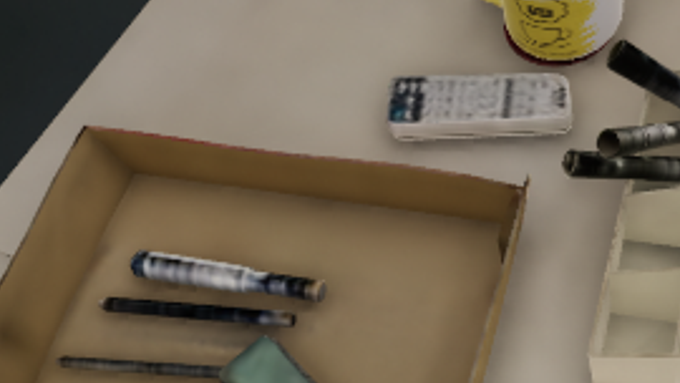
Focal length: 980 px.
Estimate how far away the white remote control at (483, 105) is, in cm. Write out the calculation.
Real size ≈ 14.2 cm
Endpoints: (385, 108), (571, 103)
Apparent size = √((571 - 385)² + (108 - 103)²) = 186 px
Depth = focal length · real size / apparent size = 980 · 14.2 / 186 = 74.8 cm
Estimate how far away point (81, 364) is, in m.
0.702
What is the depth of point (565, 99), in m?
0.728
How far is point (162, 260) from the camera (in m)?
0.718
